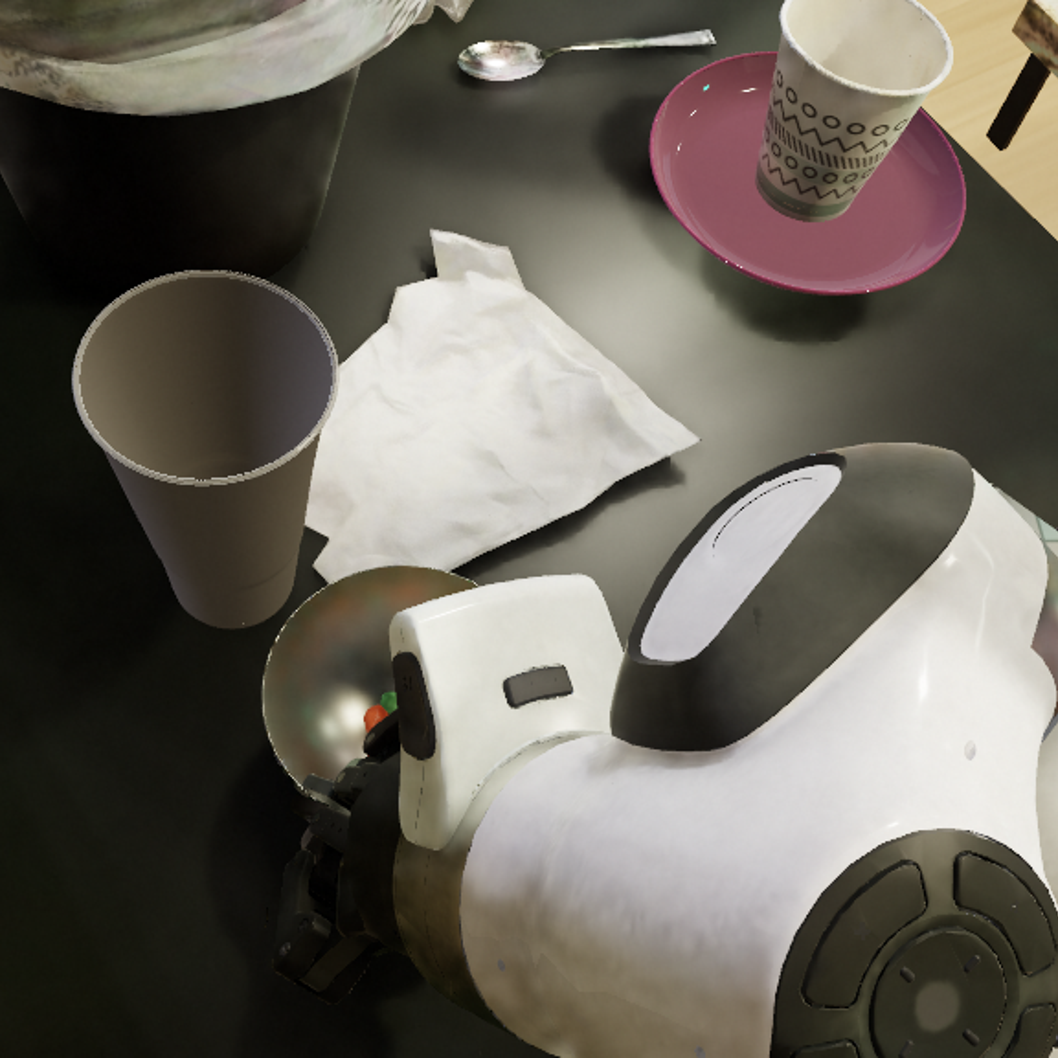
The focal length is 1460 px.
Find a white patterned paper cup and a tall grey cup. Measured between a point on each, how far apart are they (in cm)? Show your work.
White patterned paper cup: at (814, 101), depth ~ 77.1 cm
Tall grey cup: at (190, 472), depth ~ 67.0 cm
Gap in the image plane ~ 36.8 cm
Depth gap = 77.1 - 67.0 = 10.1 cm
Straight-line distance = sqrt(gap in the image plane**2 + depth gap**2) = sqrt(36.8**2 + 10.1**2) = 38.2 cm
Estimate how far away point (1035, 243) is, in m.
0.865
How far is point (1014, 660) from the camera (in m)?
0.334
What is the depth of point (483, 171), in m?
0.849
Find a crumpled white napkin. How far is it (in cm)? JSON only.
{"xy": [408, 449], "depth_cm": 74.3}
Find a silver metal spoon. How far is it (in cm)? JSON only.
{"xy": [480, 59], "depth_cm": 88.9}
